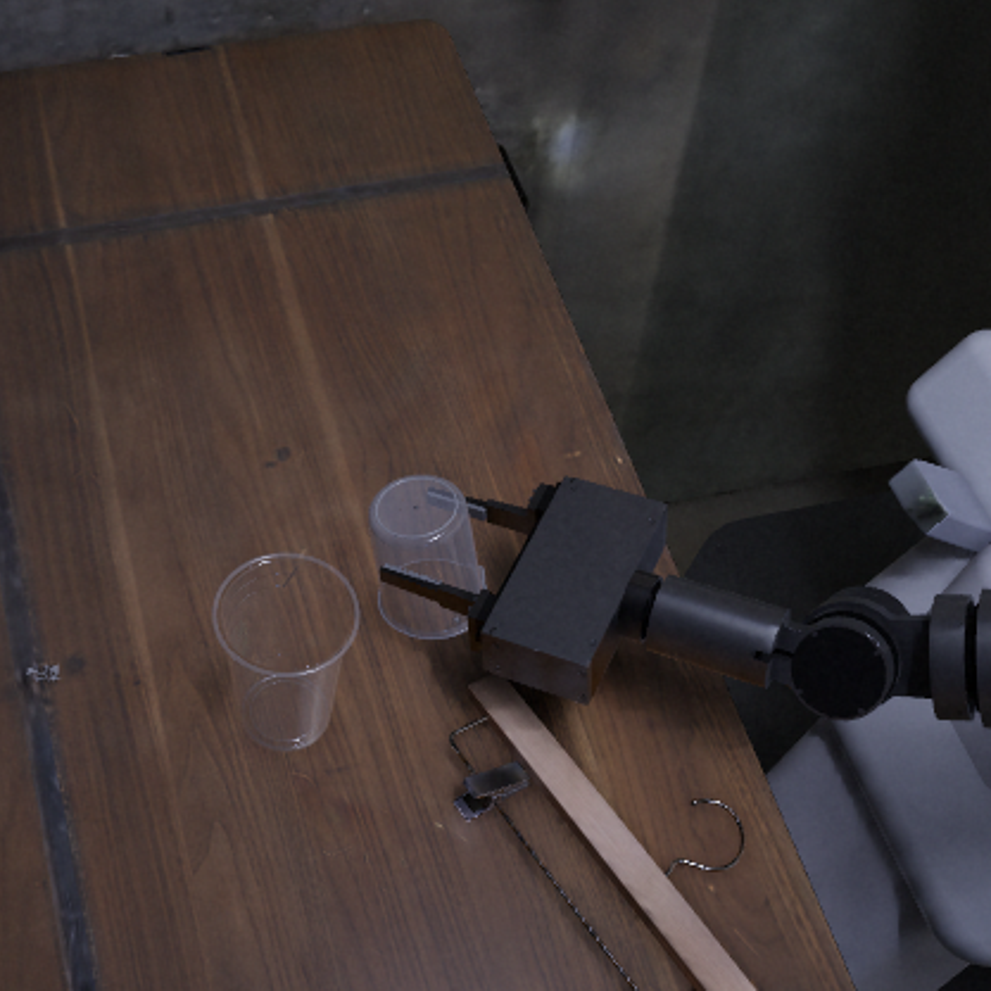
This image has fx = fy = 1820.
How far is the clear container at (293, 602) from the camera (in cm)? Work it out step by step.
Actual size ≈ 7.4 cm
Edges: (226, 652), (344, 652)
Apparent size = 344 − 226 = 118 px
Depth = focal length × actual size ÷ apparent size = 1820 × 7.4 ÷ 118 = 114.1 cm
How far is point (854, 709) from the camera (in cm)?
113.0
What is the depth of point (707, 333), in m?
2.189
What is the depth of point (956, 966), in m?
1.584
